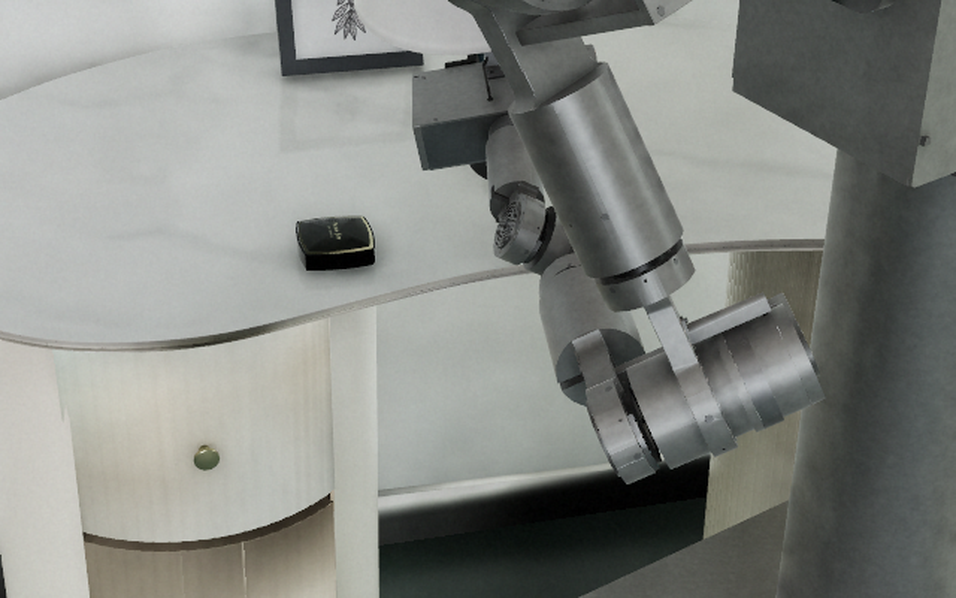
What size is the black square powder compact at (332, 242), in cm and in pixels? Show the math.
Physical size: about 7.1 cm
Edge pixels: (296, 245), (374, 240)
Size in the image = sqrt((374 - 296)^2 + (245 - 240)^2) = 78 px
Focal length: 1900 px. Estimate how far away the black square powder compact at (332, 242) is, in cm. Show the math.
Depth = focal length * physical size / size in the image = 1900 * 7.1 / 78 = 172.9 cm
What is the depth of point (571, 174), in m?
1.12
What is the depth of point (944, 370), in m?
1.38
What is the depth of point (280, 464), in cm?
181.9
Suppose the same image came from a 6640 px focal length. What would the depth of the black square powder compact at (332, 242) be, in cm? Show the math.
Depth = focal length * physical size / size in the image = 6640 * 7.1 / 78 = 604.4 cm
